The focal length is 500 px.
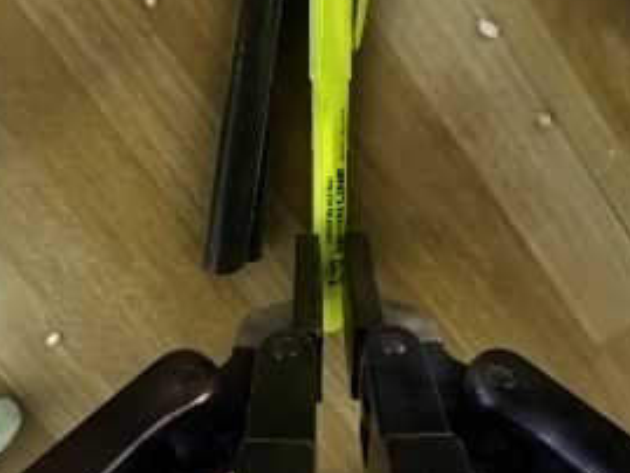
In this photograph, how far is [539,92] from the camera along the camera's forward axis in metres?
0.141

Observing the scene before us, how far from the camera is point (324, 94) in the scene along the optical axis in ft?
0.424

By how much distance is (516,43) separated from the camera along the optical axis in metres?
0.135

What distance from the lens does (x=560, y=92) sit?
0.141m

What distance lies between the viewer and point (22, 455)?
18.8cm

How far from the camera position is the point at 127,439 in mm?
93

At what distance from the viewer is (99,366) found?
0.575 feet

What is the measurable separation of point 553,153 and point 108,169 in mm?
134

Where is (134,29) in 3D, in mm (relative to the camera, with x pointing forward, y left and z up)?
(131, 52, 62)

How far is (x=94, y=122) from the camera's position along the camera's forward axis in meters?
0.142

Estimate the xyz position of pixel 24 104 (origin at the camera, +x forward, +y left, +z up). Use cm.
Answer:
(14.0, 8.6, 4.2)

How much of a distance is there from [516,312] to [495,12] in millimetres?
94

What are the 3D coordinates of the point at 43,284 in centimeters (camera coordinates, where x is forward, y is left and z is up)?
(16.3, 8.5, -1.0)

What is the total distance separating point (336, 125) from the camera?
133mm
